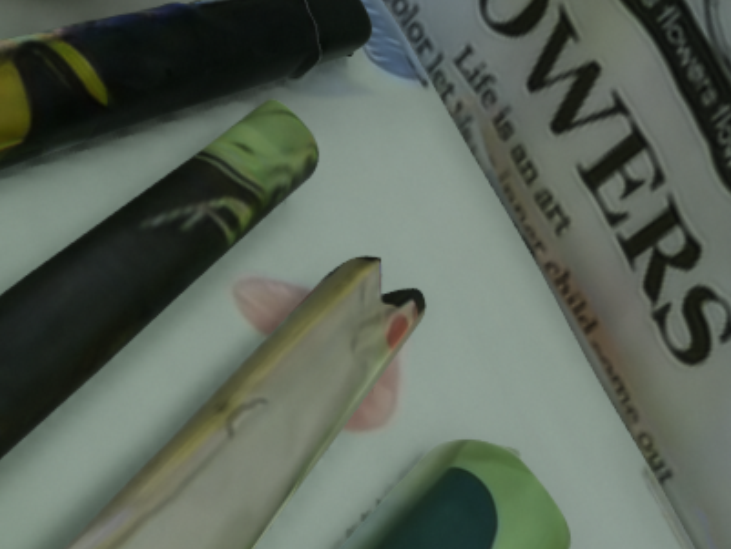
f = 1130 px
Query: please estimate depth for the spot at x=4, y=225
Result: 41.7cm
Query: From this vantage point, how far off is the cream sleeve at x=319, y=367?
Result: 40.7cm
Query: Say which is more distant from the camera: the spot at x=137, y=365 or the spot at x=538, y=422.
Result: the spot at x=538, y=422
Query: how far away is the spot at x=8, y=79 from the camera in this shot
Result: 39.8cm
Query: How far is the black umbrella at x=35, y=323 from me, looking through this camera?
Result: 36.4cm
